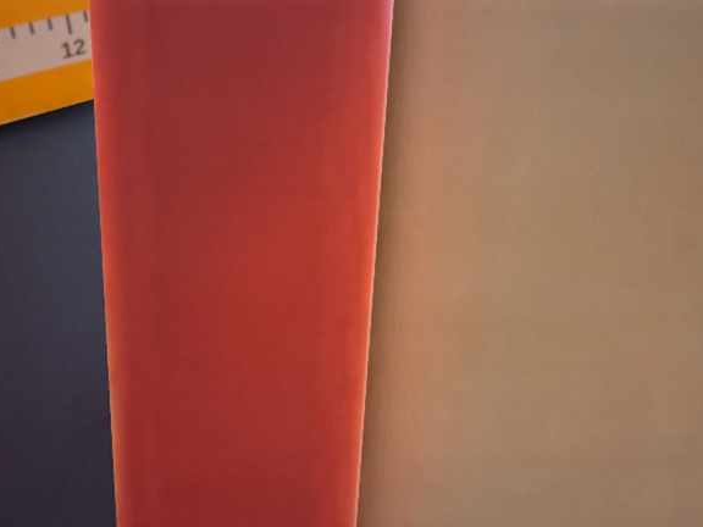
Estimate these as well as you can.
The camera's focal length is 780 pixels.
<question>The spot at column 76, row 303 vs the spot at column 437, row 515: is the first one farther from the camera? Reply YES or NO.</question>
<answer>YES.</answer>
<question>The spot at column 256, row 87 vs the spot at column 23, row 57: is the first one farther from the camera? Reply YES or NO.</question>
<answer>NO.</answer>
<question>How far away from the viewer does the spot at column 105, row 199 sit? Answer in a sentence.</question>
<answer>The spot at column 105, row 199 is at a depth of 0.033 meters.</answer>
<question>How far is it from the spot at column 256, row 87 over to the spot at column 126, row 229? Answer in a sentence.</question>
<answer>In the real scene, the spot at column 256, row 87 and the spot at column 126, row 229 are separated by 0.008 meters, point to point.</answer>
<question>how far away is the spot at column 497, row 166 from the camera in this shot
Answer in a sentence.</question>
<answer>The estimated depth of the spot at column 497, row 166 from the camera is 0.041 meters.</answer>
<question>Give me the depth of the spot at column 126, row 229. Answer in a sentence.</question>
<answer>The distance between the lens and the spot at column 126, row 229 is 0.033 meters.</answer>
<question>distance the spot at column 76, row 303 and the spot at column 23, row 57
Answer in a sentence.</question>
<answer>Taking depth into account, the spot at column 76, row 303 and the spot at column 23, row 57 are 0.096 meters apart.</answer>
